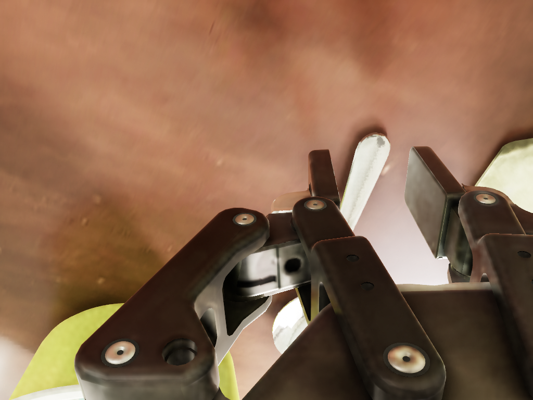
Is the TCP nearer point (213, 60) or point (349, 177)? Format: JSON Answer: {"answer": "point (349, 177)"}
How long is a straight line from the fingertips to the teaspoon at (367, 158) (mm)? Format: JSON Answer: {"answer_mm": 16}
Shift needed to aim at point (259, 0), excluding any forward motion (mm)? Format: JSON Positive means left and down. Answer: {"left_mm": 37, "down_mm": -55}
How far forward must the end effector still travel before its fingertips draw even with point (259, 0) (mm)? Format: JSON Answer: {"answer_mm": 5}
